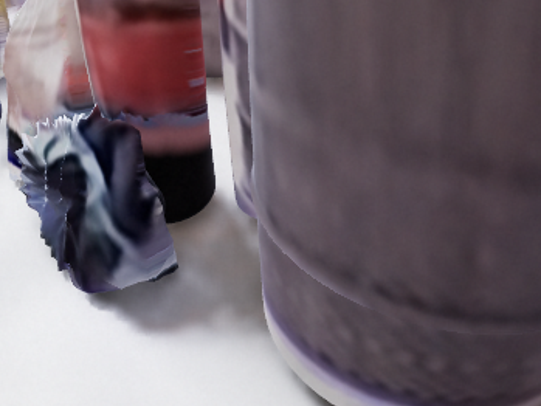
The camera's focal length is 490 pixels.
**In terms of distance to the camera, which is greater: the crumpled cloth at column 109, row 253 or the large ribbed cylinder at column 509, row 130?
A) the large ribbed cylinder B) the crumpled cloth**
B

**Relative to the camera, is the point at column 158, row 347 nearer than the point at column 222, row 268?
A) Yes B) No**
A

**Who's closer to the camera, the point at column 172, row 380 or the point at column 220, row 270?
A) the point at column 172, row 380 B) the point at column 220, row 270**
A

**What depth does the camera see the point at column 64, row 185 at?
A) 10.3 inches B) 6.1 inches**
A

